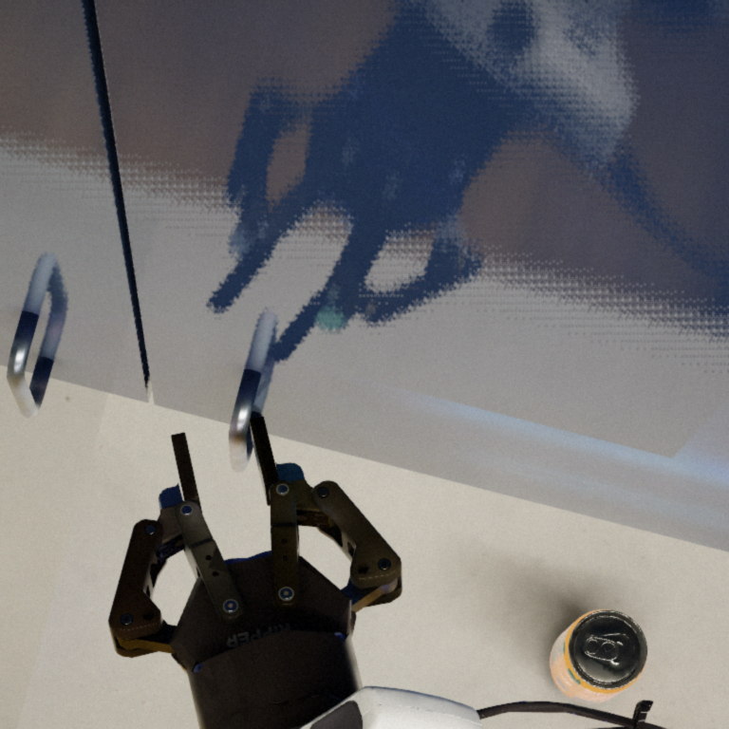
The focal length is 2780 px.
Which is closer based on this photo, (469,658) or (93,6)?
(93,6)

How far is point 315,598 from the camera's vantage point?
126.0cm

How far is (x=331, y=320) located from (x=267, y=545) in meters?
0.868

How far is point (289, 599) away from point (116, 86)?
40.9 centimetres

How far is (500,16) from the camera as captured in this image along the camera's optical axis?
74.2 centimetres

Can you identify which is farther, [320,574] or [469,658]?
[469,658]

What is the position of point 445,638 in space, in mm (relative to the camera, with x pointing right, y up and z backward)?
(58, -196, -1990)

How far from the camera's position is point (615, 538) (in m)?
2.010

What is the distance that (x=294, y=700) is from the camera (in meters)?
1.204

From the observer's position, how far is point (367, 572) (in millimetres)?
1262

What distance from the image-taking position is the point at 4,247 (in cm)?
116.5

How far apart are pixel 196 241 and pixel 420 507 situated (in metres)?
0.955

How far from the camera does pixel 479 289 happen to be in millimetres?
1033

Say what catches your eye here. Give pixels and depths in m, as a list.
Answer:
- orange can (602,669): 1.888 m

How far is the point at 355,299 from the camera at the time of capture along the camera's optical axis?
1.097m

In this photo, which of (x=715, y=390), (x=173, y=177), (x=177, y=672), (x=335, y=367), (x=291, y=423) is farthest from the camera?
(x=177, y=672)

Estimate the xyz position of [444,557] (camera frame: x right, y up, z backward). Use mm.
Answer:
(58, -139, -2002)

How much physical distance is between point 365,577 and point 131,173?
32.4 cm
